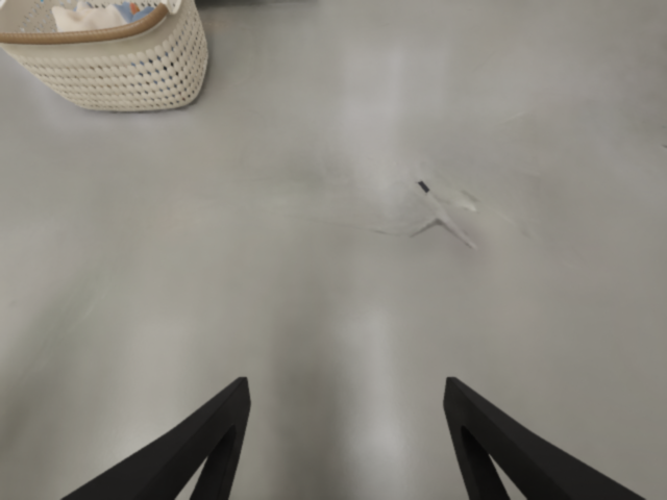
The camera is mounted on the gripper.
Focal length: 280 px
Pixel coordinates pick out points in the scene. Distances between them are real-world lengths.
point-to-point distance pixel (492, 340)–pixel (288, 176) = 38.5 centimeters
3D distance between pixel (41, 214) and pixel (175, 338) = 32.3 centimeters
depth to pixel (487, 265) = 40.2 centimeters
